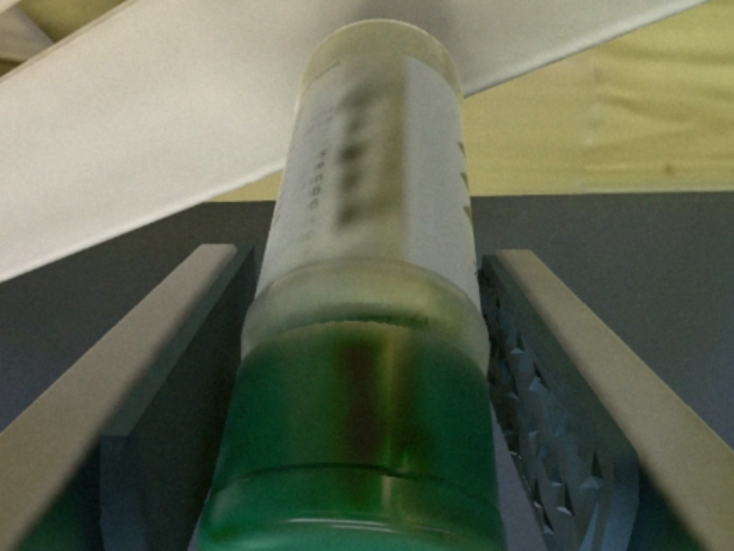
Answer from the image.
So how far away from us is the spot at pixel [95, 44] in this picture?
It's about 14.8 centimetres away.

How far from the spot at pixel [95, 44] is the spot at pixel [213, 488]?
Somewhere around 12.9 centimetres.

As seen in the photo, which lies farther from the camera: the spot at pixel [229, 173] or the spot at pixel [647, 491]?
the spot at pixel [229, 173]

